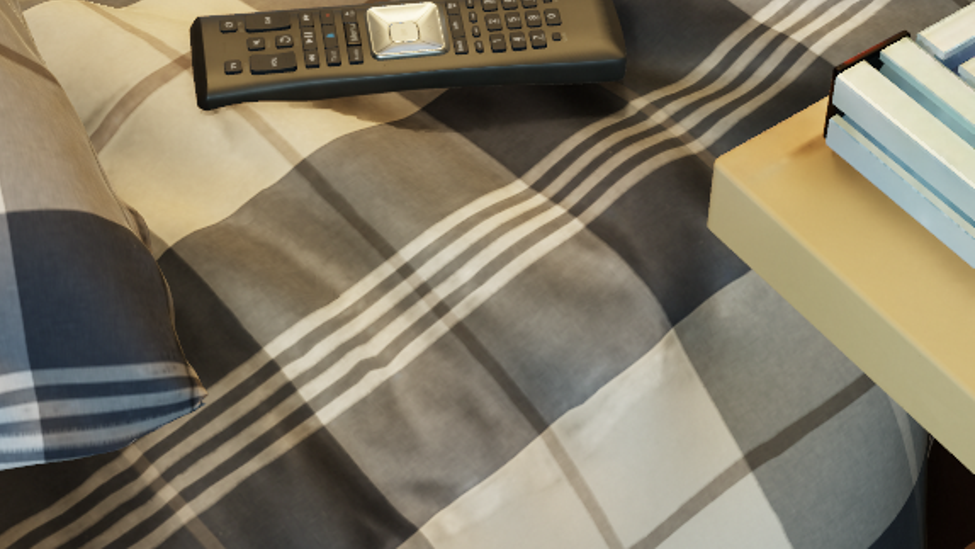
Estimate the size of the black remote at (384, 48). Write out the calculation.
True size: about 19.1 cm
Edge pixels: (192, 63), (621, 31)
Size in the image = sqrt((621 - 192)^2 + (63 - 31)^2) = 430 px
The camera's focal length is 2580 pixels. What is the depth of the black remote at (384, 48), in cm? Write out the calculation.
Distance = focal length * true size / size in the image = 2580 * 19.1 / 430 = 114.6 cm
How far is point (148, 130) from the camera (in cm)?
113.1
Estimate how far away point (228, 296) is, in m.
1.079
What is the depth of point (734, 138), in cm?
115.0
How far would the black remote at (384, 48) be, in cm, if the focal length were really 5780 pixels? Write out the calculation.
Distance = focal length * true size / size in the image = 5780 * 19.1 / 430 = 256.7 cm
